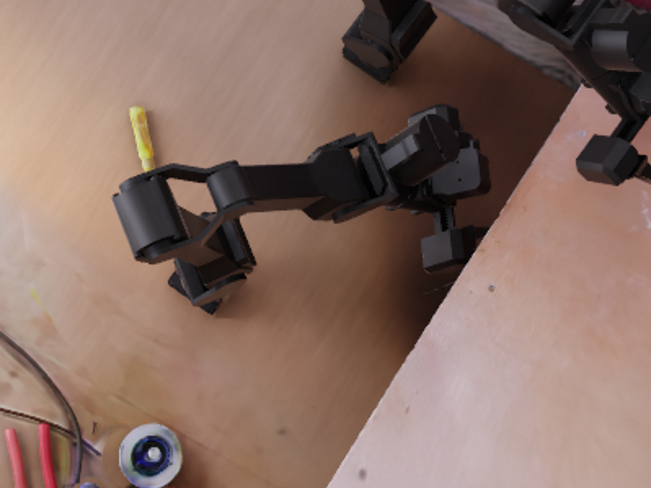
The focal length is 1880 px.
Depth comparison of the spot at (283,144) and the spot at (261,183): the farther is the spot at (283,144).
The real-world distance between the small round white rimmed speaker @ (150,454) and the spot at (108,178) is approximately 0.34 metres.
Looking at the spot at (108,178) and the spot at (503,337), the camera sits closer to the spot at (503,337).
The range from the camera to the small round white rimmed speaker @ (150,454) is 2.14 metres.
